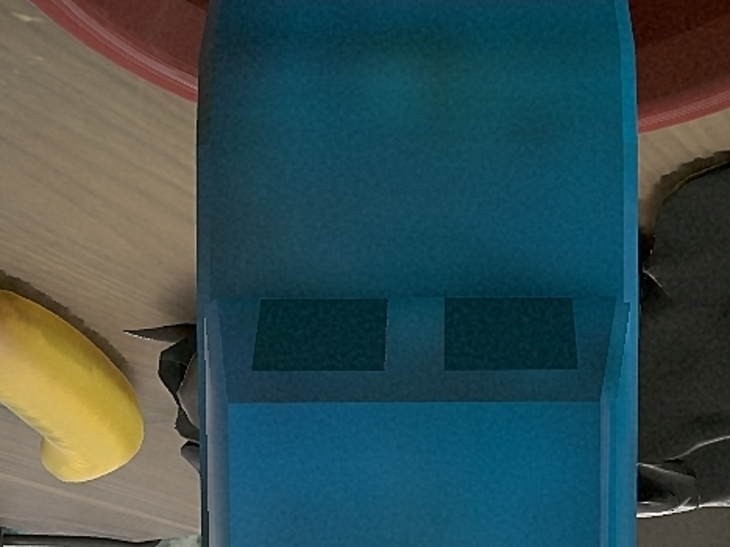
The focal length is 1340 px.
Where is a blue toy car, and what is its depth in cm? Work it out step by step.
Location: (468, 229)
Endpoints: (199, 435), (637, 435)
Span in pixels = 637 - 199 = 438 px
Real span ~ 3.0 cm
Distance = focal length * real span / span in pixels = 1340 * 3.0 / 438 = 9.2 cm
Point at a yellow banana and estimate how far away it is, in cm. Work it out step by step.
Location: (100, 409)
Endpoints: (7, 406), (87, 338)
Span in pixels = sqrt((87 - 7)**2 + (406 - 338)**2) = 105 px
Real span ~ 3.6 cm
Distance = focal length * real span / span in pixels = 1340 * 3.6 / 105 = 45.9 cm
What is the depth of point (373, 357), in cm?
9.1
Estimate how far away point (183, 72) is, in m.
0.146
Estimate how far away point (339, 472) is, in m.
0.089
